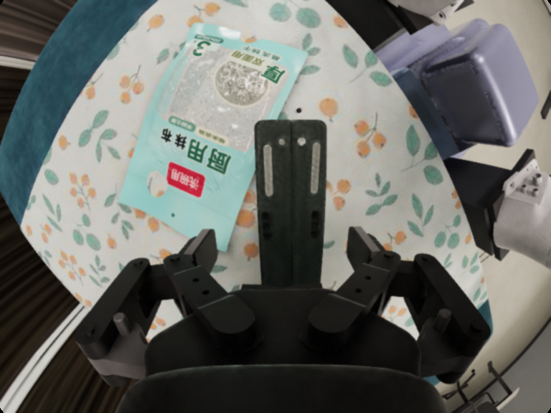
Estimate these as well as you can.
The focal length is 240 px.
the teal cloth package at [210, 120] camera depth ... 25 cm
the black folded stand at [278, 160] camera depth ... 19 cm
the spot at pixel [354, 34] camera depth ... 25 cm
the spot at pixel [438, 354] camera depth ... 5 cm
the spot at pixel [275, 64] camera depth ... 25 cm
